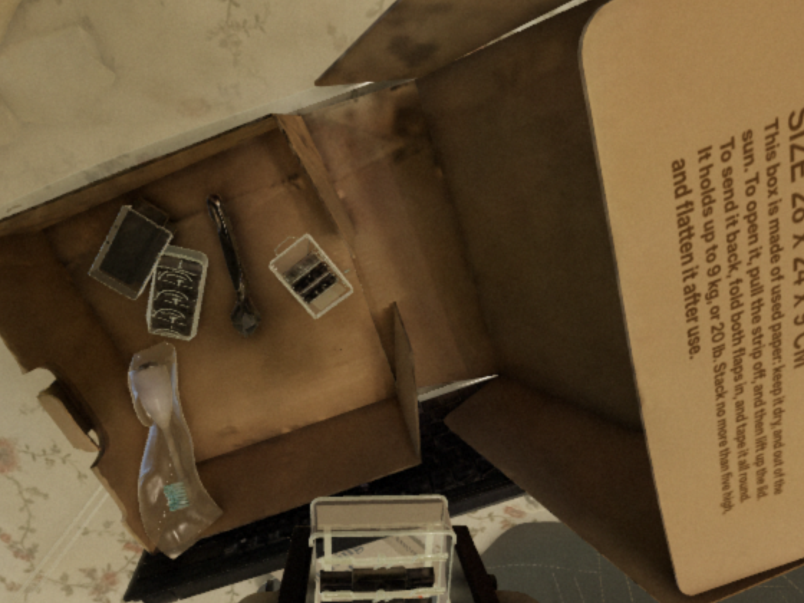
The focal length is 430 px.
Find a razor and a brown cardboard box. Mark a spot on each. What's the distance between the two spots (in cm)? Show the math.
Razor: pixel (244, 326), depth ≈ 39.2 cm
Brown cardboard box: pixel (717, 150), depth ≈ 12.9 cm
Offset in the image plane ≈ 21.8 cm
Depth offset = 39.2 - 12.9 = 26.3 cm
Total distance = √(offset in the image plane² + depth offset²) = √(21.8² + 26.3²) = 34.2 cm
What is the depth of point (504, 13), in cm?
21.0
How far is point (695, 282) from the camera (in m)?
0.14
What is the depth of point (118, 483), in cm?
35.5
